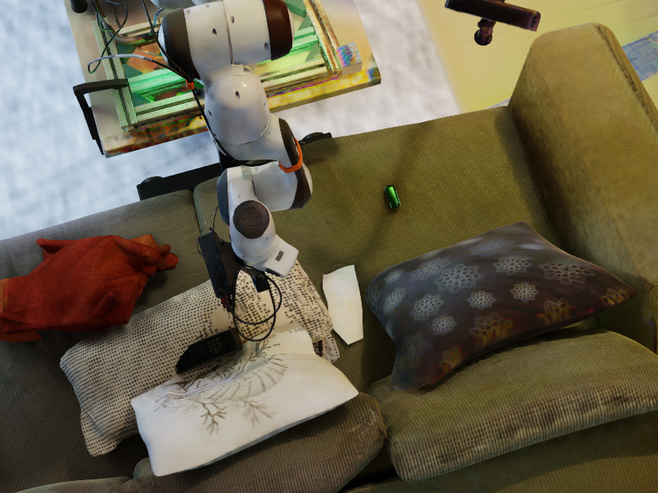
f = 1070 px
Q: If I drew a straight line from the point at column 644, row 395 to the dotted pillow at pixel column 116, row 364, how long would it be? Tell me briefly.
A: Just about 3.6 feet.
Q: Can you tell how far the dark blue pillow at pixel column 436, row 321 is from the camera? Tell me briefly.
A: Depth: 7.3 feet.
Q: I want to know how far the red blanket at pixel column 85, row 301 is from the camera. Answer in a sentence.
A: The camera is 7.6 feet from the red blanket at pixel column 85, row 301.
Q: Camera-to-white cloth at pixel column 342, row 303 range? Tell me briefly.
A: 8.3 feet.
